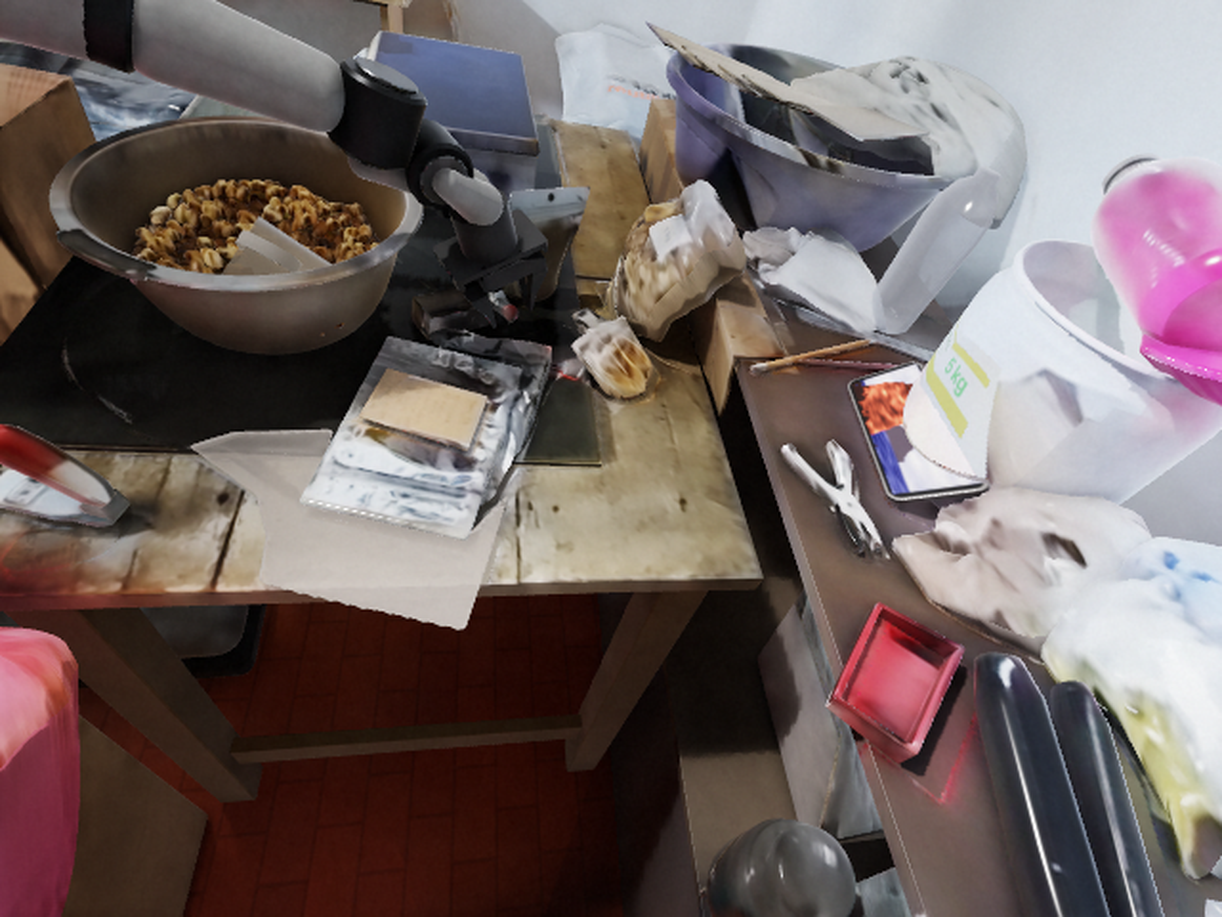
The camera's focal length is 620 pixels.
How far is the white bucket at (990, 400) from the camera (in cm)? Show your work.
Physical span ≈ 19.6 cm
Edge pixels: (970, 305), (1125, 500)
Span in pixels = sqrt((1125 - 970)^2 + (500 - 305)^2) = 249 px
Distance from the camera = focal length * physical span / span in pixels = 620 * 19.6 / 249 = 48.8 cm
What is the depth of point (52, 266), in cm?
102.1
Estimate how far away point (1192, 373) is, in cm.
39.4
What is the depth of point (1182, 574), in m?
0.44
